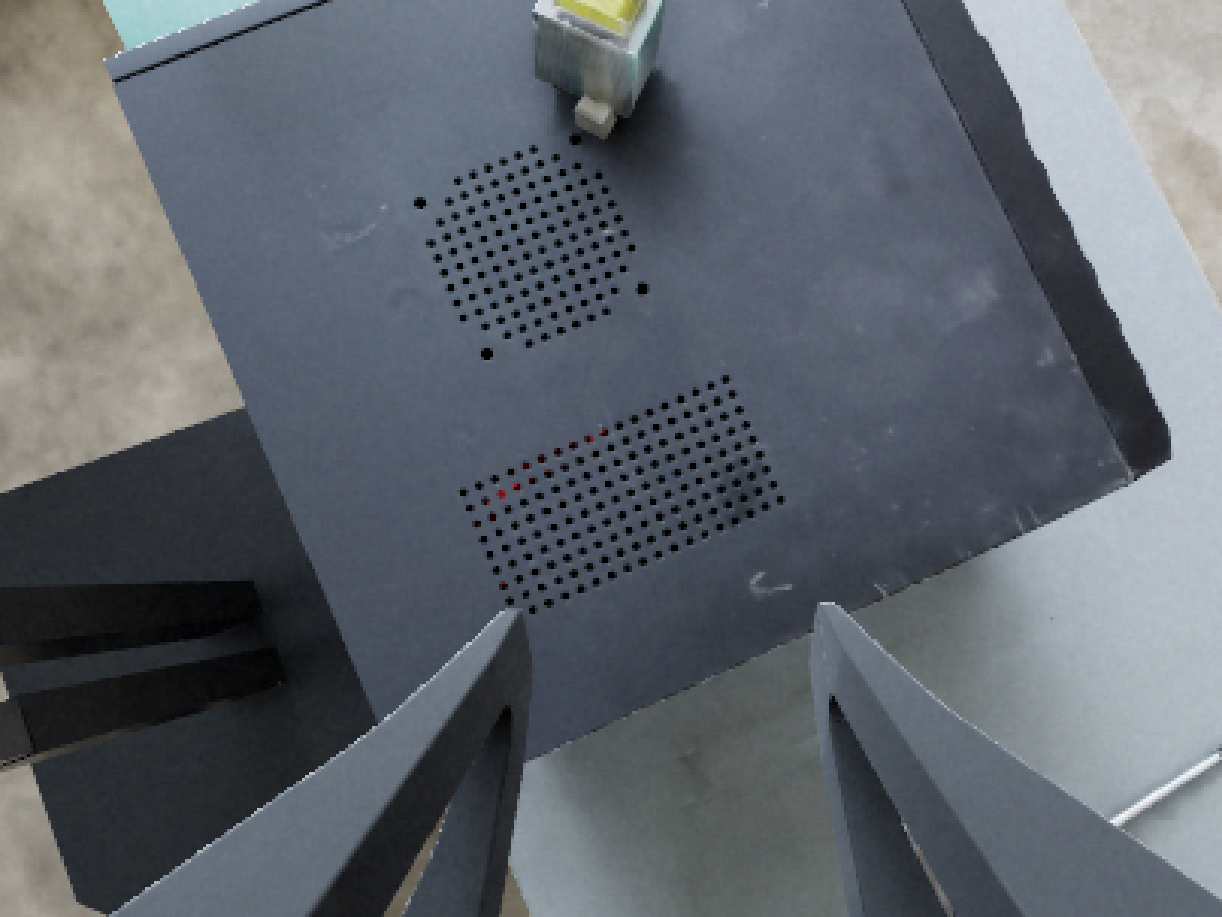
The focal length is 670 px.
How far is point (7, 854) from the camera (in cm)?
108.6
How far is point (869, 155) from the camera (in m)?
0.292
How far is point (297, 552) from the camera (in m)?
0.902
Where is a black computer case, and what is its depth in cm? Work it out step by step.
Pixel: (431, 407)
Edges: (257, 435), (1022, 116)
Span in pixels = √((1022 - 257)² + (435 - 116)²) = 829 px
Real span ≈ 35.7 cm
Distance from the camera = focal length · real span / span in pixels = 670 · 35.7 / 829 = 28.9 cm
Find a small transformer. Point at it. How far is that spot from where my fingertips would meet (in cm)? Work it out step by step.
Where the fingertips would meet: pixel (671, 635), depth ≈ 11.1 cm
Small transformer: pixel (588, 55), depth ≈ 26.3 cm
Ahead = object depth - fingertip depth = 26.3 - 11.1 = 15.2 cm
Right of the fingertips ≈ -4.0 cm
Down from the fingertips ≈ -20.3 cm
Total distance = √(ahead² + right² + down²) = √(15.2² + (-4.0)² + (-20.3)²) = 25.7 cm
